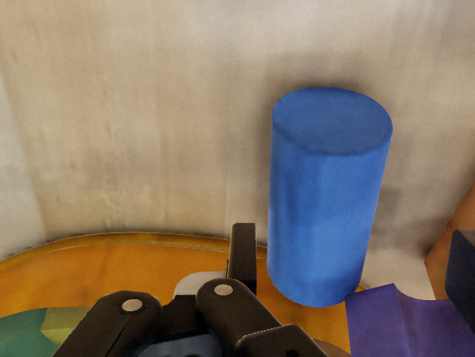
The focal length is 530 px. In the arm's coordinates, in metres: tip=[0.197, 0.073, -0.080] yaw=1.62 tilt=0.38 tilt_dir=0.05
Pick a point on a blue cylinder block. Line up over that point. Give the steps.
Blue cylinder block: pixel (317, 125)
Going straight down, the gripper lands at: (345, 218)
Offset right in the picture ≈ -0.011 m
Offset up in the picture ≈ 0.027 m
Picture right, in the arm's axes = (cos(yaw), sin(yaw)) = (cos(1.62), sin(1.62)) = (-0.049, 0.999)
Picture up, in the arm's axes = (-sin(yaw), cos(yaw)) = (-0.999, -0.049)
Move = offset right · picture right + offset up · picture up = -0.011 · (-0.049, 0.999) + 0.027 · (-0.999, -0.049) = (-0.026, -0.012) m
Goal = tip + move = (0.197, 0.073) + (-0.026, -0.012) = (0.171, 0.061) m
Length of the move = √((-0.026)² + (-0.012)²) = 0.029 m
Lined up already (within 0.02 m)? 0.029 ≥ 0.02, so no
